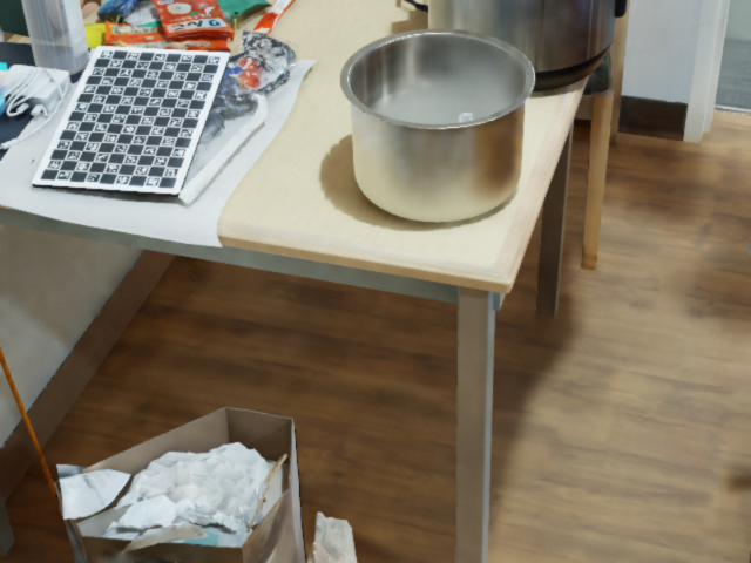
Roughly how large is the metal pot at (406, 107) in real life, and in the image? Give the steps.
Actual size ≈ 21.1 cm
Edge pixels: (352, 124), (523, 124)
Apparent size = 523 - 352 = 171 px
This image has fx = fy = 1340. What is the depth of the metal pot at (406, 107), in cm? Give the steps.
Distance from the camera = focal length · actual size / apparent size = 1340 · 21.1 / 171 = 165.3 cm
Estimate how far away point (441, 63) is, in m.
1.783
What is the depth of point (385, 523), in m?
2.312
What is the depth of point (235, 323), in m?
2.738
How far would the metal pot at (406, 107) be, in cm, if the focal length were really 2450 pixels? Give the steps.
Distance from the camera = focal length · actual size / apparent size = 2450 · 21.1 / 171 = 302.3 cm
